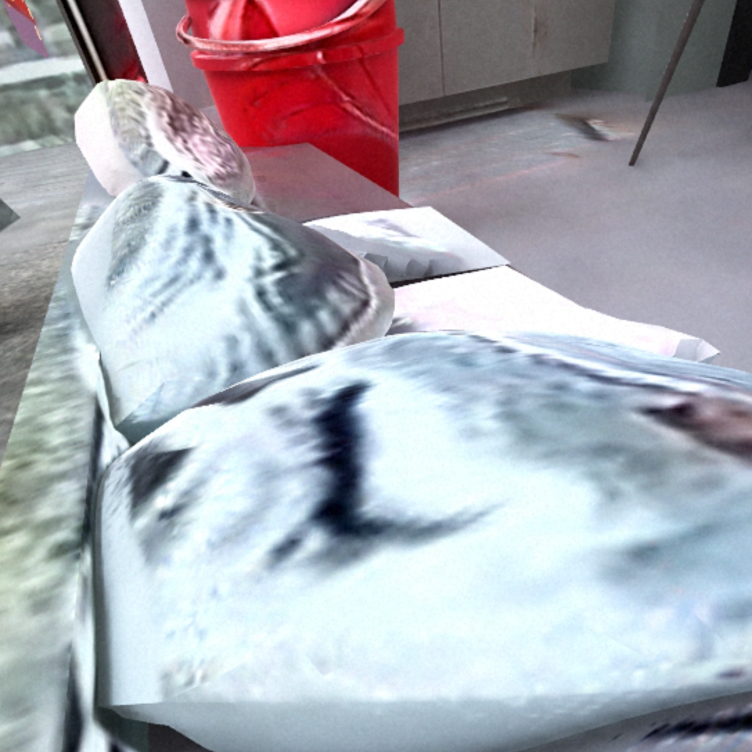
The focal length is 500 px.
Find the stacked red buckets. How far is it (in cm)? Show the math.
Pixel: (321, 57)
Opposite edges: (191, 57), (398, 68)
Apparent size = √((398 - 191)² + (68 - 57)²) = 207 px
Real size ≈ 28.3 cm
Depth = focal length × real size / apparent size = 500 × 28.3 / 207 = 68.4 cm
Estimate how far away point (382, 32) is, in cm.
67.8
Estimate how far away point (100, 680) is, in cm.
11.7
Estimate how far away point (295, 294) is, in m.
0.212
